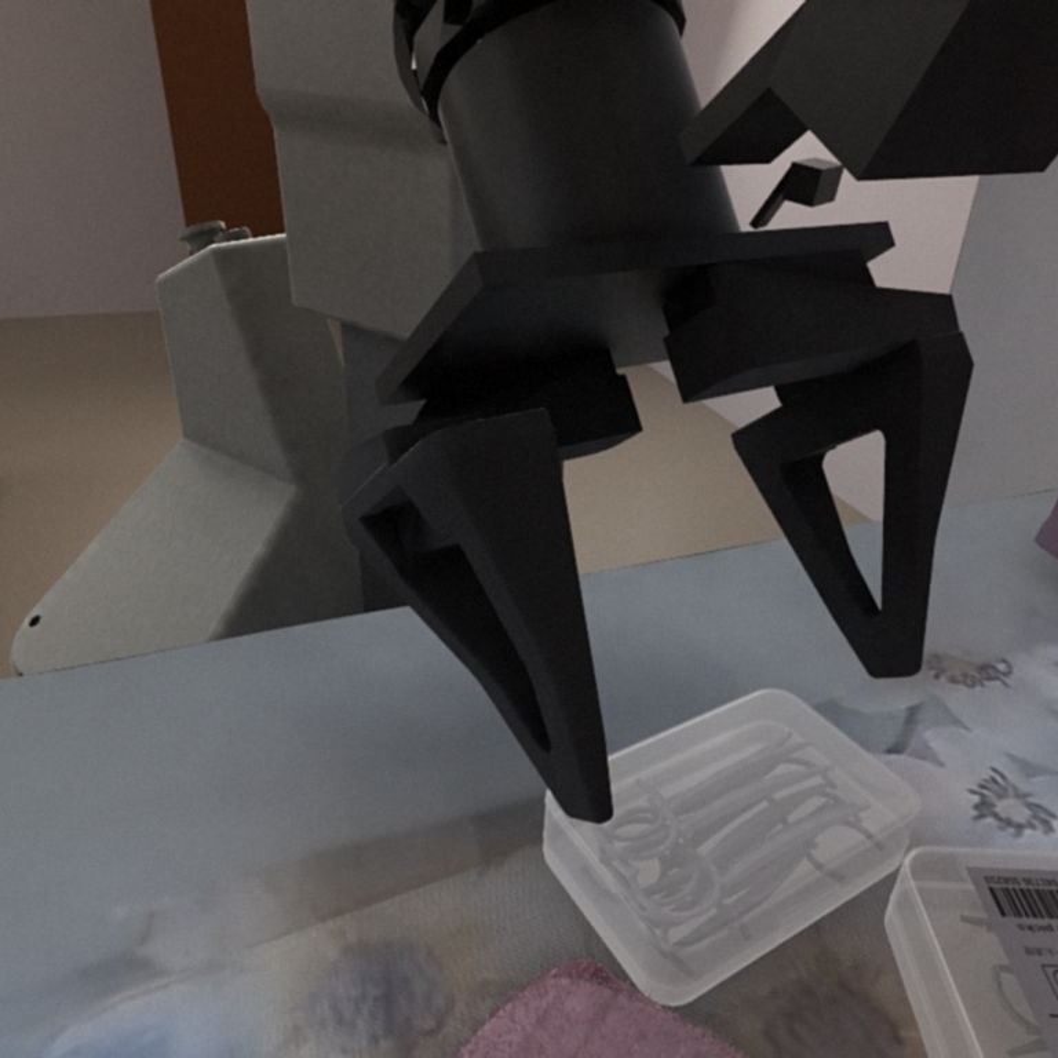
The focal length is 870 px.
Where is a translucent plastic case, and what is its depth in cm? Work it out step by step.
Position in the image: (823, 816)
Edge pixels: (668, 728), (798, 931)
Apparent span = √((798 − 668)² + (931 − 728)²) = 241 px
Real span ≈ 5.5 cm
Depth = focal length × real span ÷ apparent span = 870 × 5.5 ÷ 241 = 19.9 cm
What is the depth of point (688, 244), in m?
0.164
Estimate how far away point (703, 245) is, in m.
0.166
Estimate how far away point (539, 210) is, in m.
0.172
